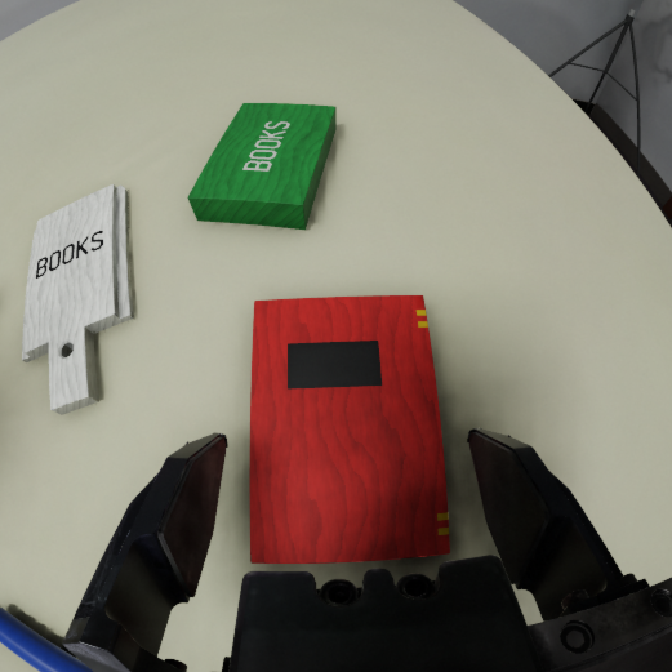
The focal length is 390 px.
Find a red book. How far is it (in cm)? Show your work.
Position in the image: (312, 470)
Opposite edges: (250, 432), (440, 426)
Size in the image = √((440 - 250)² + (432 - 426)²) = 190 px
Real size ≈ 6.6 cm
Distance from the camera = focal length × real size / size in the image = 390 × 6.6 / 190 = 13.5 cm
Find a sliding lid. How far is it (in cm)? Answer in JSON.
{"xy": [65, 289], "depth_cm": 16.3}
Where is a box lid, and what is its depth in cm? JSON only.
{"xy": [253, 151], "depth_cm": 17.5}
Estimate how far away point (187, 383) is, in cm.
15.5
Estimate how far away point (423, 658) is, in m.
0.04
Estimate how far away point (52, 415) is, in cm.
15.2
